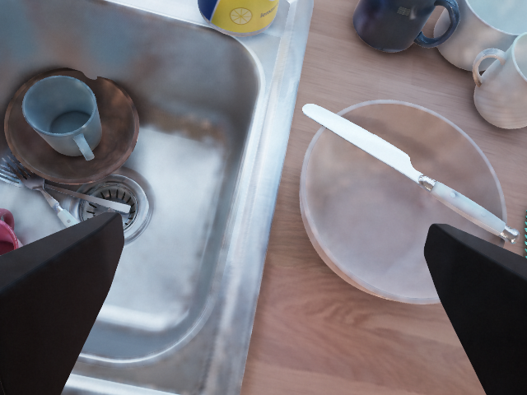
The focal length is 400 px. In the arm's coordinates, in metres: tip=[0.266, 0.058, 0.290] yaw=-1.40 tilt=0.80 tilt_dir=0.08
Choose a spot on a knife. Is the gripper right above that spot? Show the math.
Knife: pixel (330, 119)
Spot straight below the gripper: (226, 312)
Offset right in the picture: about 0.082 m
Offset up in the picture: about 0.170 m
Picture right, in the arm's axes = (cos(yaw), sin(yaw)) = (cos(-1.40), sin(-1.40)) = (0.170, -0.985)
Picture up, in the arm's axes = (-sin(yaw), cos(yaw)) = (0.985, 0.170)
Move = offset right * picture right + offset up * picture up = 0.082 * (0.170, -0.985) + 0.170 * (0.985, 0.170) = (0.181, -0.052) m
Goal = tip + move = (0.266, 0.058) + (0.181, -0.052) = (0.447, 0.006) m
Length of the move = sqrt(0.181^2 + (-0.052)^2) = 0.188 m
Lined up (within 0.02 m)? 0.188 >= 0.02, so no
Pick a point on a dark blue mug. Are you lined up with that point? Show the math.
Dark blue mug: pixel (403, 16)
Spot straight below the gripper: (226, 312)
Offset right in the picture: about 0.186 m
Offset up in the picture: about 0.338 m
Picture right, in the arm's axes = (cos(yaw), sin(yaw)) = (cos(-1.40), sin(-1.40)) = (0.170, -0.985)
Picture up, in the arm's axes = (-sin(yaw), cos(yaw)) = (0.985, 0.170)
Move = offset right * picture right + offset up * picture up = 0.186 * (0.170, -0.985) + 0.338 * (0.985, 0.170) = (0.365, -0.126) m
Goal = tip + move = (0.266, 0.058) + (0.365, -0.126) = (0.631, -0.068) m
Length of the move = sqrt(0.365^2 + (-0.126)^2) = 0.386 m
Lined up (within 0.02 m)? 0.386 >= 0.02, so no
